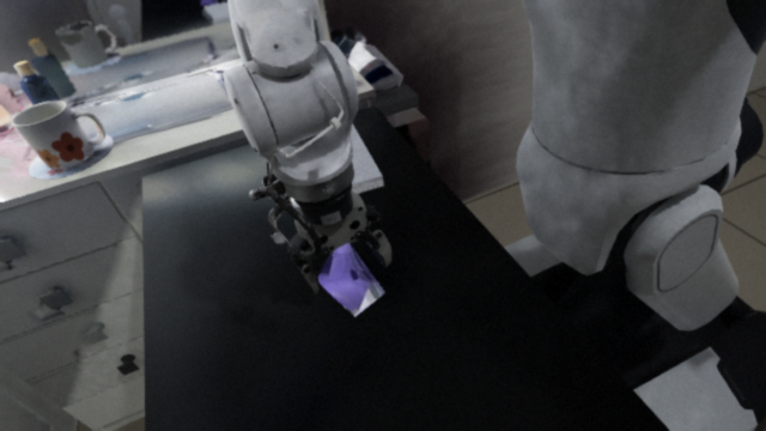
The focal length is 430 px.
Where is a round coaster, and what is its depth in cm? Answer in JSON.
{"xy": [52, 174], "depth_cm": 79.5}
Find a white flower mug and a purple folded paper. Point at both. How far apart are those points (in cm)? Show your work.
White flower mug: at (44, 127), depth ≈ 74.7 cm
Purple folded paper: at (345, 266), depth ≈ 58.6 cm
Gap in the image plane ≈ 57.7 cm
Depth gap = 74.7 - 58.6 = 16.1 cm
Straight-line distance = √(gap in the image plane² + depth gap²) = √(57.7² + 16.1²) = 59.9 cm
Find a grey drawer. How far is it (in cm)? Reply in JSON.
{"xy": [24, 293], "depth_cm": 87.4}
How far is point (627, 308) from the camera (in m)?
0.904
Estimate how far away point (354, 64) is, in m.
1.139
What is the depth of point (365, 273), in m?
0.573
